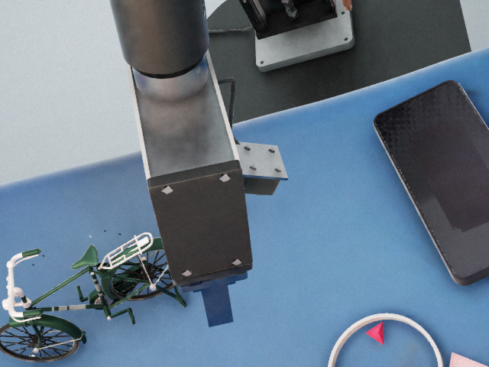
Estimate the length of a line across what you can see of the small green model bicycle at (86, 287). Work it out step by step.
Physical span ≈ 12.6 cm
Edges: (9, 318), (159, 259)
Span in the image = √((159 - 9)² + (318 - 259)²) = 161 px
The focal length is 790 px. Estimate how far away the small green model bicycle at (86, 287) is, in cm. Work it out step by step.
Depth = focal length × physical span / span in the image = 790 × 12.6 / 161 = 61.8 cm
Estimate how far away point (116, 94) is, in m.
1.96
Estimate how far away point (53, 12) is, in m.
2.23
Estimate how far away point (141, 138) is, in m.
0.38
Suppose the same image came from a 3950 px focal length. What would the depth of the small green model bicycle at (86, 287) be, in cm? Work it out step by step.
Depth = focal length × physical span / span in the image = 3950 × 12.6 / 161 = 309.1 cm
